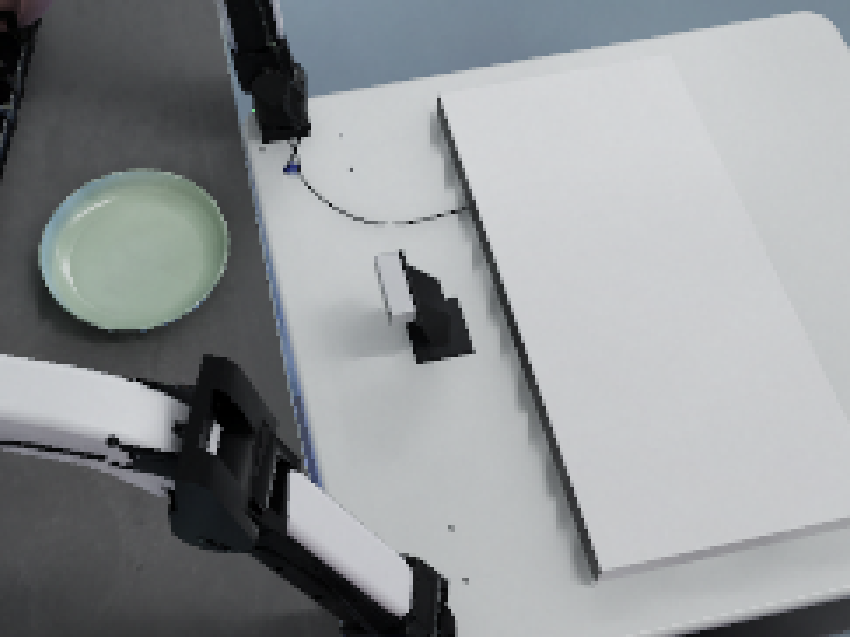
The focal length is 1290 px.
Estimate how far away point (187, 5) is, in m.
1.580
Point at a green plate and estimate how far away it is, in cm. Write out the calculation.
Position in the image: (152, 222)
Opposite edges: (70, 312), (197, 185)
Apparent size = sqrt((197 - 70)**2 + (312 - 185)**2) = 180 px
Real size ~ 19.5 cm
Depth = focal length * real size / apparent size = 1290 * 19.5 / 180 = 139.8 cm
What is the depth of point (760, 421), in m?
1.216
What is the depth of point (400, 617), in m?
0.994
